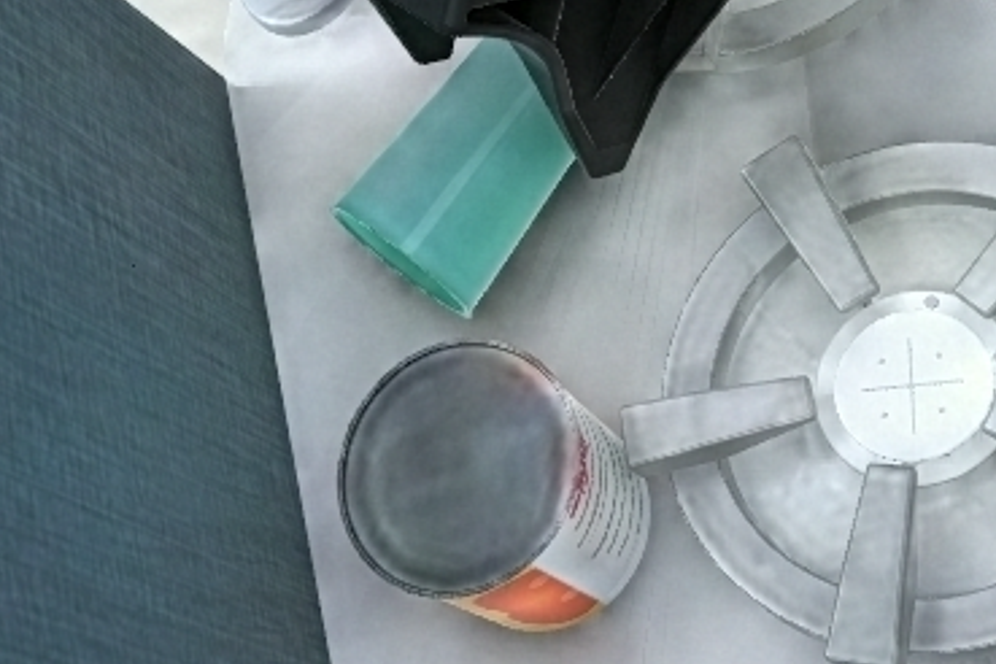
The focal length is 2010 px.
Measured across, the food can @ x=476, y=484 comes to 3 inches.
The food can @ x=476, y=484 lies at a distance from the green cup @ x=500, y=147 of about 4 inches.
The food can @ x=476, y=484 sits 19 inches from the camera.
